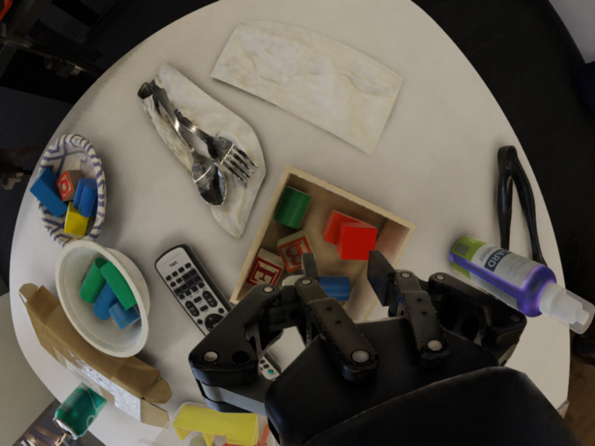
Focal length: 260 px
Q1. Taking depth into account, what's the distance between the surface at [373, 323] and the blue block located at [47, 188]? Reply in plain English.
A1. Straight-line distance, the surface at [373, 323] to the blue block located at [47, 188]: 37.6 cm.

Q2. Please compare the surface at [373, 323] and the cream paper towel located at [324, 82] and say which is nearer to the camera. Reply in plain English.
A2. Comparing how far the surface at [373, 323] and the cream paper towel located at [324, 82] are from the camera, the nearer is the surface at [373, 323].

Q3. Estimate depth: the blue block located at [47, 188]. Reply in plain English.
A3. From where the picture was taken, the blue block located at [47, 188] is about 21.8 cm away.

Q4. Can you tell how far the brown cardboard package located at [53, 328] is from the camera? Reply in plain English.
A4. Seen from the camera, the brown cardboard package located at [53, 328] lies at a depth of 23.4 cm.

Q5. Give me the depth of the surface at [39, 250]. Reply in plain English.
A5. Along the camera's viewing axis, the surface at [39, 250] is 28.1 cm out.

